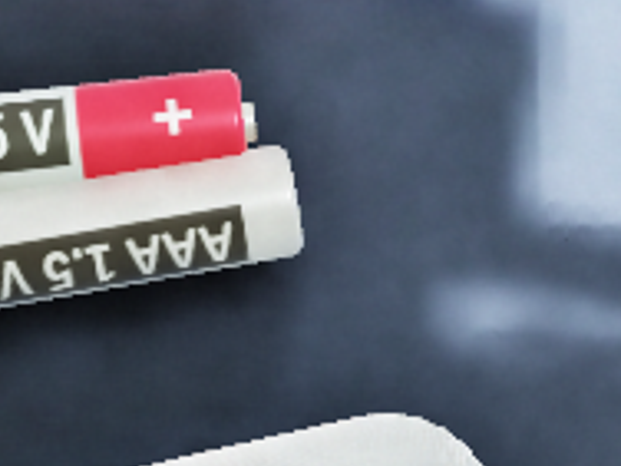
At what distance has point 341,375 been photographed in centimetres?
19.5

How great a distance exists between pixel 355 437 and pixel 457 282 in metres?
0.03

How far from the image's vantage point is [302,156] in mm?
201

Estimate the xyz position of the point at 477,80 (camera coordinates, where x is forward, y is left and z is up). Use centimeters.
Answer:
(20.3, -1.5, 1.4)

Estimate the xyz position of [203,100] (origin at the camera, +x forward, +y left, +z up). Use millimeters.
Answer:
(191, 9, 11)

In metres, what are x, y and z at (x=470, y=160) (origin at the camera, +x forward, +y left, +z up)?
(0.201, -0.015, 0.007)

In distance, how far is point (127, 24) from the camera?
0.669ft

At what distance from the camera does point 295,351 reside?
0.20 m

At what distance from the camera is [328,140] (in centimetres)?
20.1

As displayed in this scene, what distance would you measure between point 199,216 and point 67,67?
0.078 feet

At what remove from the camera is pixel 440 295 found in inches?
7.77

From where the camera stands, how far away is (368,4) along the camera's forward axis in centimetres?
20.5

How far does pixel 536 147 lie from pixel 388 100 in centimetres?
1.4

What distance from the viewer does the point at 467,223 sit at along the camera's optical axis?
0.654ft

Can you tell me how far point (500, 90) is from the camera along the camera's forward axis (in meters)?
0.20
